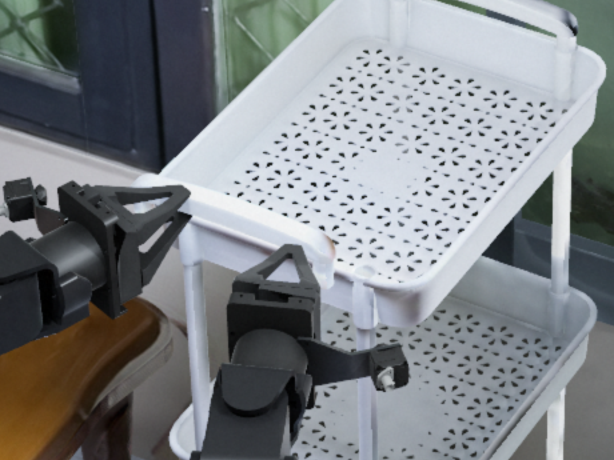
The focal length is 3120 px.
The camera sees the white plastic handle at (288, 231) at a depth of 2.48 m.
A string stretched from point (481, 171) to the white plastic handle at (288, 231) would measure 0.32 m.
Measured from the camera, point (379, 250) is 2.66 m away.
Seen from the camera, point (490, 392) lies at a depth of 2.94 m.
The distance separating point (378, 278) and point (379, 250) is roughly 0.04 m.
